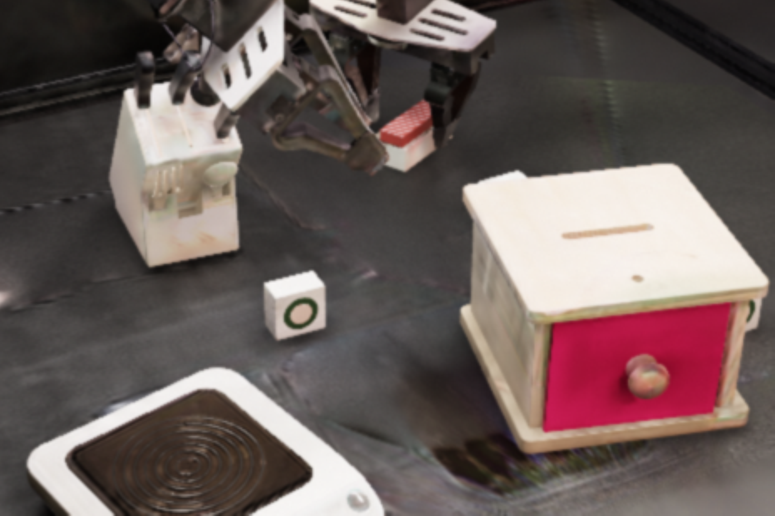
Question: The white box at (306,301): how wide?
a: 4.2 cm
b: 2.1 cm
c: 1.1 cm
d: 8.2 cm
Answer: a

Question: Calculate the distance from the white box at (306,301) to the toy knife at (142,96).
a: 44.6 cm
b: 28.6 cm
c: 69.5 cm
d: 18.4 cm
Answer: d

